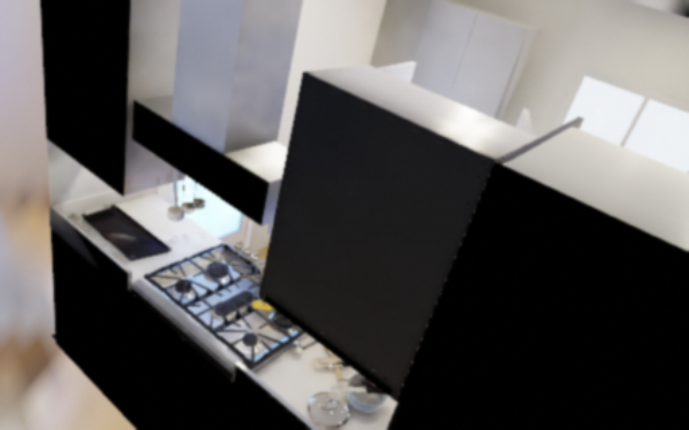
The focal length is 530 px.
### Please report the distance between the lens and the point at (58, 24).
2.29 m

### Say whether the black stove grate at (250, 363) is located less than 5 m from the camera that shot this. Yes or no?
Yes

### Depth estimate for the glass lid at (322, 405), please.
2.22 m

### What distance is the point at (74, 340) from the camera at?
3.14 m

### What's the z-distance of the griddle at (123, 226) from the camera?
2.97 m

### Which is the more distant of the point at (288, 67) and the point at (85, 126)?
The point at (85, 126)

